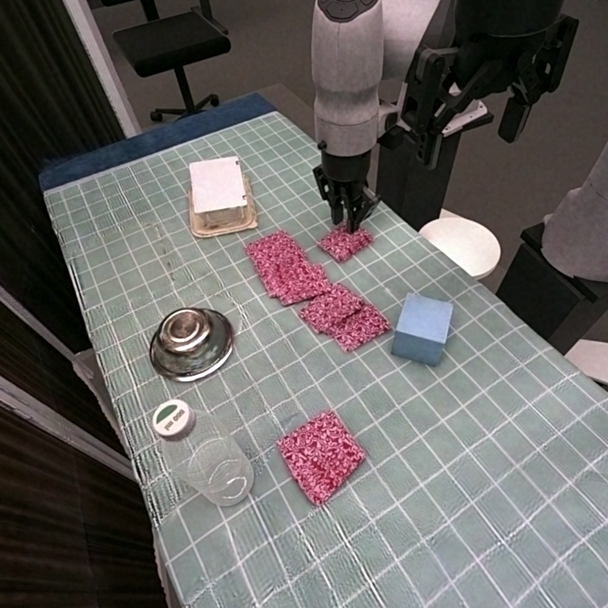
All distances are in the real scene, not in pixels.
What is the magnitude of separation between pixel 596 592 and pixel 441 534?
0.535ft

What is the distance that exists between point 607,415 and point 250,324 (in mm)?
525

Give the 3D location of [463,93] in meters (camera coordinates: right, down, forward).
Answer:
(0.128, -0.169, 0.319)

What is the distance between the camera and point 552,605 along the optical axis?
1.392 ft

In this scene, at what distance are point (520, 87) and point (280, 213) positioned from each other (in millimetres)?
529

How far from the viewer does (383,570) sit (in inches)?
17.91

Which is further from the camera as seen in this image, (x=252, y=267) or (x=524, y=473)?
(x=252, y=267)

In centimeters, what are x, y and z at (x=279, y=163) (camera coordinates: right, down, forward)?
(-5.6, -32.0, 91.3)

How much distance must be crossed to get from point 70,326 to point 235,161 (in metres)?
0.816

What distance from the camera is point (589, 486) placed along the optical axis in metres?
0.487

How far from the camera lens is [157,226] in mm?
816

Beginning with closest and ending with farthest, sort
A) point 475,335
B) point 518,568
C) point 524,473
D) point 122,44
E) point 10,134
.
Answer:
point 518,568
point 524,473
point 475,335
point 10,134
point 122,44

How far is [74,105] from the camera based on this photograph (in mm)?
914

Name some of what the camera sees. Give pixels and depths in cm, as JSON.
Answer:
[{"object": "pink patterned square", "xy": [373, 321], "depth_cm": 64.4}, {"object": "container", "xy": [222, 198], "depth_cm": 76.4}, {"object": "office chair", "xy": [189, 32], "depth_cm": 191.4}, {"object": "clear water bottle", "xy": [211, 463], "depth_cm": 38.6}, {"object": "blue cube block", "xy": [422, 341], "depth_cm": 55.3}]

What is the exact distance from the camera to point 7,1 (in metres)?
0.747

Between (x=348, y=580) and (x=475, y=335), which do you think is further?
(x=475, y=335)

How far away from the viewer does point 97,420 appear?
1084 mm

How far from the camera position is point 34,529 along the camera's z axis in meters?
0.610
